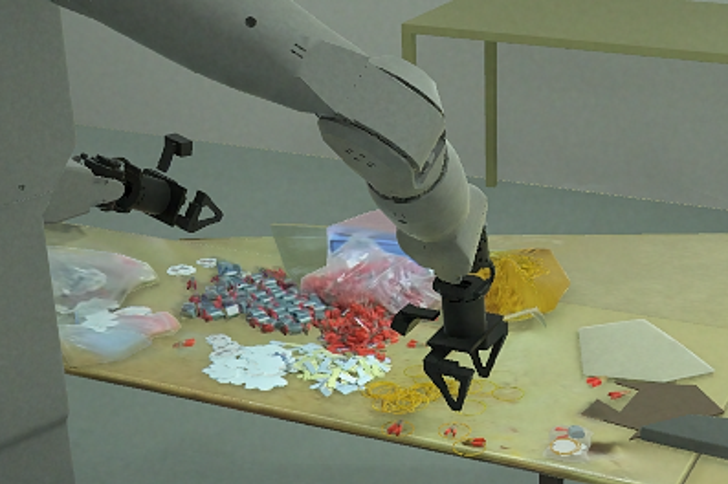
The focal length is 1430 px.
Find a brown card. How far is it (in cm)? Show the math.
Pixel: (640, 413)
Endpoints: (585, 408), (723, 414)
Span in pixels = √((723 - 585)² + (414 - 408)²) = 138 px
True span ≈ 20.0 cm
Depth = focal length · true span / span in pixels = 1430 · 20.0 / 138 = 207.2 cm
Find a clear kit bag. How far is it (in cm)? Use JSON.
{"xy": [562, 439], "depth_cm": 196.8}
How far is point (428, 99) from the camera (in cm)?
141.6
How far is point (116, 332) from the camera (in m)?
2.286
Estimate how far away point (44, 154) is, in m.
1.667
